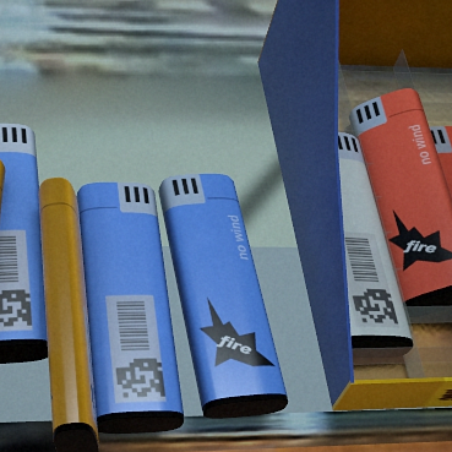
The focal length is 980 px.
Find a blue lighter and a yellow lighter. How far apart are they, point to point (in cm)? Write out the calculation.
Blue lighter: at (205, 265), depth ≈ 29.6 cm
Yellow lighter: at (66, 433), depth ≈ 24.8 cm
Offset across the image ≈ 5.7 cm
Depth offset = 29.6 - 24.8 = 4.8 cm
Total distance = √(offset across the image² + depth offset²) = √(5.7² + 4.8²) = 7.5 cm
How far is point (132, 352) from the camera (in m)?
0.276
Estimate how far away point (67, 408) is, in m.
0.249
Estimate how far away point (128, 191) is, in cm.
30.6
